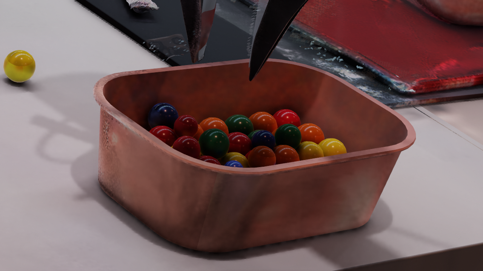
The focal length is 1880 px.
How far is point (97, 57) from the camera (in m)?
1.142
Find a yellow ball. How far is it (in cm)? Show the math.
Pixel: (17, 63)
Edges: (3, 66), (35, 66)
Apparent size = 35 - 3 = 32 px
Real size ~ 1.8 cm
Distance from the camera = focal length * real size / apparent size = 1880 * 1.8 / 32 = 105.8 cm
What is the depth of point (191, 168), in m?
0.917
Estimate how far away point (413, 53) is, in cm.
126.0
